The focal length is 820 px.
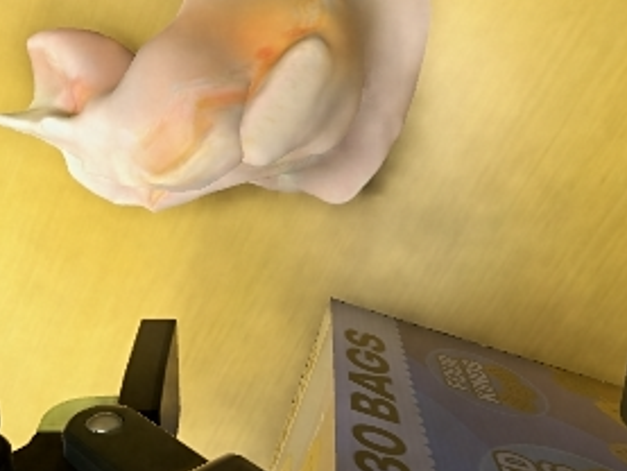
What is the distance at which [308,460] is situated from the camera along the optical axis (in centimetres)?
38.0

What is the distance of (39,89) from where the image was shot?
421 mm

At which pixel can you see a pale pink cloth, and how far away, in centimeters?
[220,109], 34.4 centimeters

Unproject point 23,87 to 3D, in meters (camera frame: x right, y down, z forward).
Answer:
(-0.160, -0.082, 0.443)

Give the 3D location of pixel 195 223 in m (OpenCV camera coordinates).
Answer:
(-0.069, -0.007, 0.473)

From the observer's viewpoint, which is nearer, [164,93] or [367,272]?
[164,93]

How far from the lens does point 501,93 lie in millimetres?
463

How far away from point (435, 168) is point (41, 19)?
23.0 centimetres

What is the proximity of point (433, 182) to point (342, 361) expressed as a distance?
0.407 ft

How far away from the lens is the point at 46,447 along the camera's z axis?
0.370ft

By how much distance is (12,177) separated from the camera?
1.501 feet

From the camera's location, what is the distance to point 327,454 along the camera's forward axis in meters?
0.34

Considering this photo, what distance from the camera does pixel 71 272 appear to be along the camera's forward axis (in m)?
0.48

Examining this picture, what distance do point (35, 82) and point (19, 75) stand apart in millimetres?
21

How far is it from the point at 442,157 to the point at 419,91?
0.04 meters

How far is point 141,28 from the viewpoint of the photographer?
0.44m
